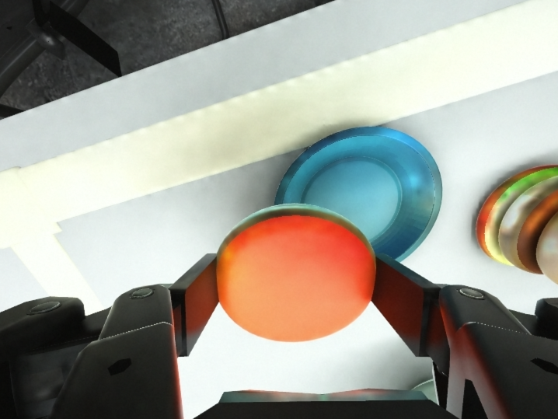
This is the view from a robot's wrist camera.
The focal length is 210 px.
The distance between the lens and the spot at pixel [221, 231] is 14 centimeters.
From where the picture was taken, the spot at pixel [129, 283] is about 16 centimeters away.
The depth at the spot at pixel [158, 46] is 78 centimeters.
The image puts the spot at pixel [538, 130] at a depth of 13 centimeters.
